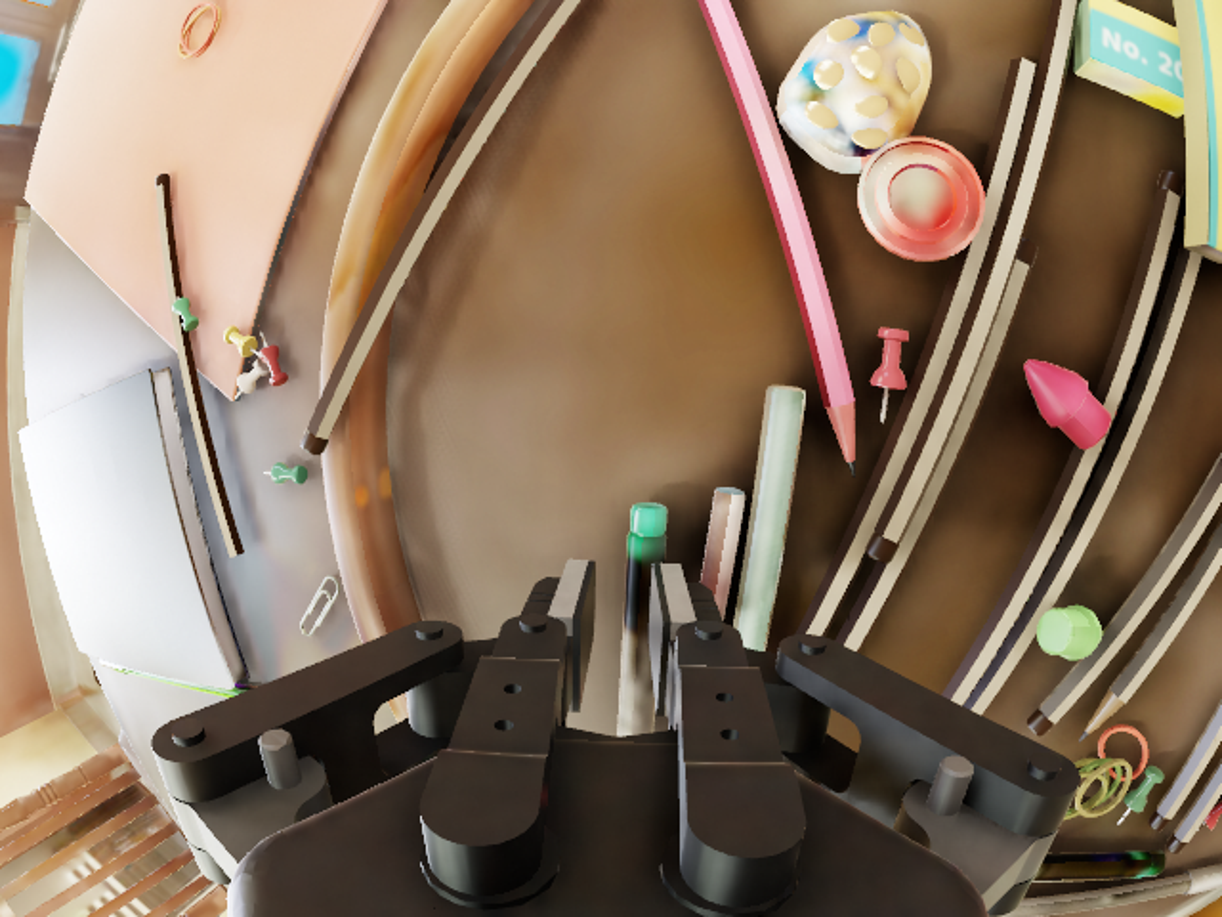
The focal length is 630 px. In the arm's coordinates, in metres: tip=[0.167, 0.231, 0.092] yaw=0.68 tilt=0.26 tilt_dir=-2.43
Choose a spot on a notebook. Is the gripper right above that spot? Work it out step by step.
Notebook: pixel (146, 585)
Going straight down, the gripper lands at: (633, 593)
Gap right in the image ~ -0.257 m
Gap up in the image ~ -0.054 m
Image right, in the arm's axes = (cos(yaw), sin(yaw)) = (cos(0.68), sin(0.68)) = (0.778, 0.629)
Image up, in the arm's axes = (-sin(yaw), cos(yaw)) = (-0.629, 0.778)
Move = gap right * image right + gap up * image up = -0.257 * (0.778, 0.629) + (-0.054) * (-0.629, 0.778) = (-0.166, -0.204) m
Target = tip + move = (0.167, 0.231) + (-0.166, -0.204) = (0.001, 0.027) m
Length of the move = sqrt((-0.166)**2 + (-0.204)**2) = 0.263 m
Lined up (within 0.02 m)? 0.263 >= 0.02, so no
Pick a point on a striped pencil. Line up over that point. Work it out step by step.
Striped pencil: pixel (375, 308)
Going straight down, the gripper lands at: (633, 593)
Gap right in the image ~ -0.069 m
Gap up in the image ~ 0.072 m
Image right, in the arm's axes = (cos(yaw), sin(yaw)) = (cos(0.68), sin(0.68)) = (0.778, 0.629)
Image up, in the arm's axes = (-sin(yaw), cos(yaw)) = (-0.629, 0.778)
Move = gap right * image right + gap up * image up = -0.069 * (0.778, 0.629) + 0.072 * (-0.629, 0.778) = (-0.099, 0.013) m
Target = tip + move = (0.167, 0.231) + (-0.099, 0.013) = (0.068, 0.244) m
Length of the move = sqrt((-0.099)**2 + 0.013**2) = 0.100 m
Already lined up (within 0.02 m)? 0.100 >= 0.02, so no
